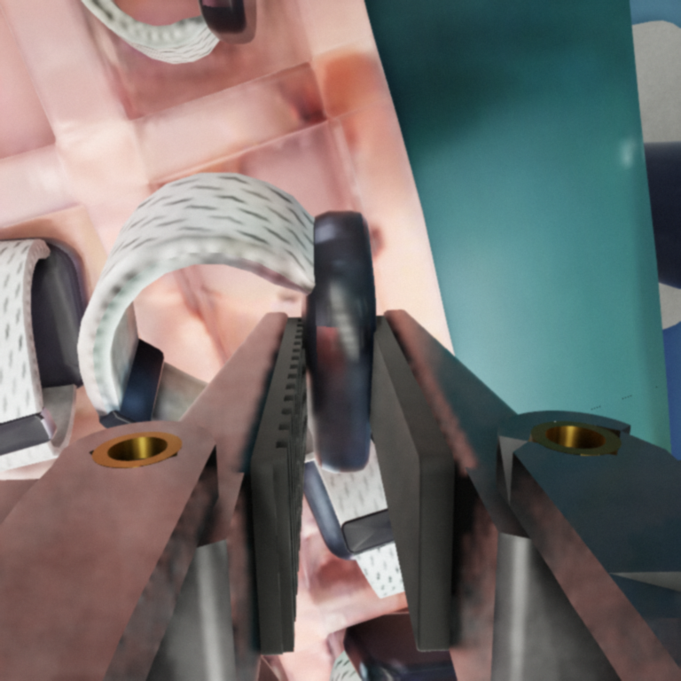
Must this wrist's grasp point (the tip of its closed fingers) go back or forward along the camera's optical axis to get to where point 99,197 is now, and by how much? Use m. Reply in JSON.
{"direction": "forward", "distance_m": 0.060}

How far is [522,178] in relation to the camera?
0.756 ft

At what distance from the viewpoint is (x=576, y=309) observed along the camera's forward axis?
0.249m

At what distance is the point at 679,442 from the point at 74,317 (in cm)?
124.9

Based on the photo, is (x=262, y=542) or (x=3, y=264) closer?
(x=262, y=542)

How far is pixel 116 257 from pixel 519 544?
83mm

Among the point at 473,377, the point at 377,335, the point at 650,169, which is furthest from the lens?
the point at 650,169

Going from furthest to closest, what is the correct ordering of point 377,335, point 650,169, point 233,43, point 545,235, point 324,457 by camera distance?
1. point 650,169
2. point 545,235
3. point 233,43
4. point 324,457
5. point 377,335

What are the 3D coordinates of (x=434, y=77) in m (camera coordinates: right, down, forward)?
(0.033, -0.094, 0.215)

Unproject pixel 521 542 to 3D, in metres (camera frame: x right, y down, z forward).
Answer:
(0.012, 0.013, 0.039)

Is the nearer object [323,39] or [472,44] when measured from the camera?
[323,39]

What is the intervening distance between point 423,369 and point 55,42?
0.147m

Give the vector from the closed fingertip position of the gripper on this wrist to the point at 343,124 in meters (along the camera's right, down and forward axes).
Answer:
(0.002, -0.069, 0.064)

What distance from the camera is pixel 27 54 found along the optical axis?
0.529 ft

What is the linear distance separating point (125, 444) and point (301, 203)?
166mm

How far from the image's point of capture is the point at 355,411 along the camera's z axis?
0.361 feet

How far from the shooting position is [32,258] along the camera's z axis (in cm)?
17.5

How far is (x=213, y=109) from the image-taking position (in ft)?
0.561

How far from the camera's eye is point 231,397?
6.6 centimetres

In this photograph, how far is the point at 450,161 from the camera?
22.5cm

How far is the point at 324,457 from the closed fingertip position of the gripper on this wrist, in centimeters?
2.0

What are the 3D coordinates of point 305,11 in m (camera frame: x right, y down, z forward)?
(-0.010, -0.092, 0.168)

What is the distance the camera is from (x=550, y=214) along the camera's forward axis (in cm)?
23.6

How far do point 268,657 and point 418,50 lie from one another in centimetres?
25.0

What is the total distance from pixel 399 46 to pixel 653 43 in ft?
2.934

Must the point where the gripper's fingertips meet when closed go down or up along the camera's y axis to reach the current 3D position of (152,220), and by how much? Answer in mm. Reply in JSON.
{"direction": "up", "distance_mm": 25}
